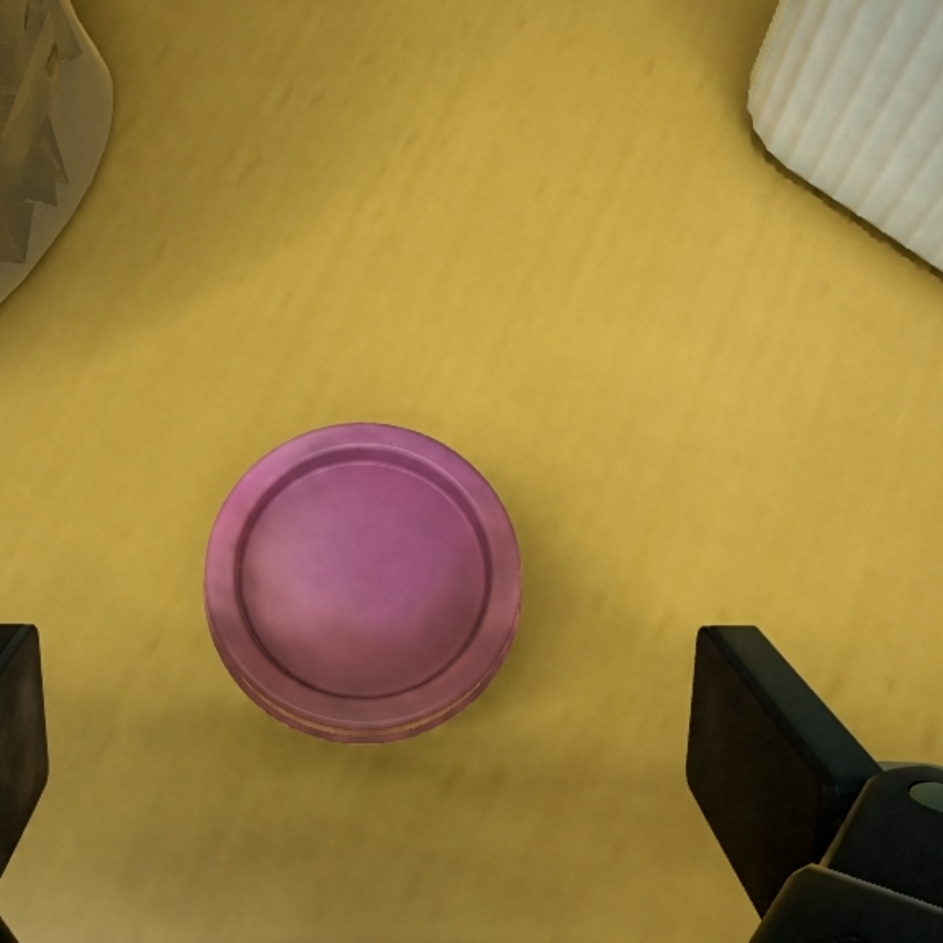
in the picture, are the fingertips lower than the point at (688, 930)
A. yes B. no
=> B
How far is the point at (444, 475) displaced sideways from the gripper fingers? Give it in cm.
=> Right: 1.2 cm
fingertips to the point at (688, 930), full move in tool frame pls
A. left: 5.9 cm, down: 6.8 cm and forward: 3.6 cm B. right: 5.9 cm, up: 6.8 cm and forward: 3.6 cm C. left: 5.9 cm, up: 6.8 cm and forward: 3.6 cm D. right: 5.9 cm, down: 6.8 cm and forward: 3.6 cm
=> D
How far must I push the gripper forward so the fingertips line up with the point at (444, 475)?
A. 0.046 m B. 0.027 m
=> B
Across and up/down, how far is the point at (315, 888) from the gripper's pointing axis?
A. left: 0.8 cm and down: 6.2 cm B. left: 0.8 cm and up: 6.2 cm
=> A
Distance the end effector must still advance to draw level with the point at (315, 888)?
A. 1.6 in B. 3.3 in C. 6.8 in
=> A
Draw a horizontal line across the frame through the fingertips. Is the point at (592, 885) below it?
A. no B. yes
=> B
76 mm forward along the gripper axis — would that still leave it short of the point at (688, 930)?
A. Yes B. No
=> B
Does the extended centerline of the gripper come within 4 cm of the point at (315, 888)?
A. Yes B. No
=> B
